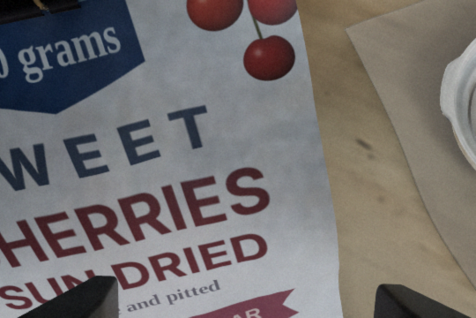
Lining my fingers up with pixel <16, 102> takes a sideways move of 5.4 cm left.
For the fingers to line up with pixel <3, 251>, the hand should shift 6.6 cm left.
Relative to the gripper, pixel <331, 171> is on the right.
The remaining forward travel before the fingers are even with pixel <16, 102> is 4.5 cm.
